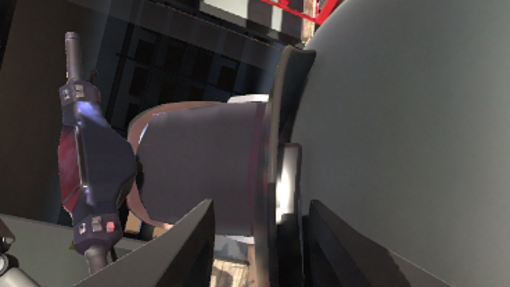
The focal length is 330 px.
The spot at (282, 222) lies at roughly 19.1 cm from the camera.
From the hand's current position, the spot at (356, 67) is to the right.
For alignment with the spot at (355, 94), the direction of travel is right.
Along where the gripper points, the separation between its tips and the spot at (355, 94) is 4.9 cm.
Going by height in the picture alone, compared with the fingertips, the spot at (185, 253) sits lower.
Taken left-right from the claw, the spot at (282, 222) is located 1.2 cm right.
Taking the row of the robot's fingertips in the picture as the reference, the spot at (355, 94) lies above it.
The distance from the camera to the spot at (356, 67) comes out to 14.8 cm.
